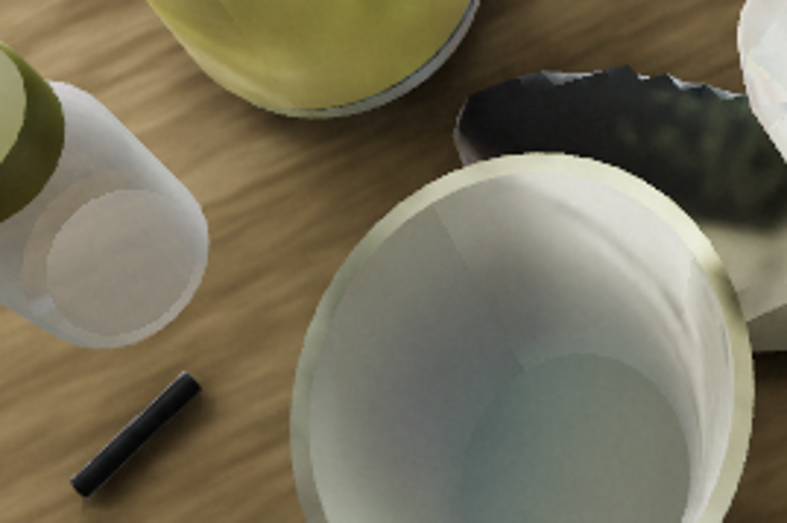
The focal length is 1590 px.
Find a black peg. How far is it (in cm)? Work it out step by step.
Pixel: (98, 466)
Opposite edges: (76, 492), (193, 379)
Size in the image = √((193 − 76)² + (492 − 379)²) = 163 px
Real size ≈ 3.2 cm
Depth = focal length × real size ÷ size in the image = 1590 × 3.2 ÷ 163 = 31.2 cm
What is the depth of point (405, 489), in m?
0.28
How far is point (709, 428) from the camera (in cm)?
27.8
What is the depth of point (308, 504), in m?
0.24
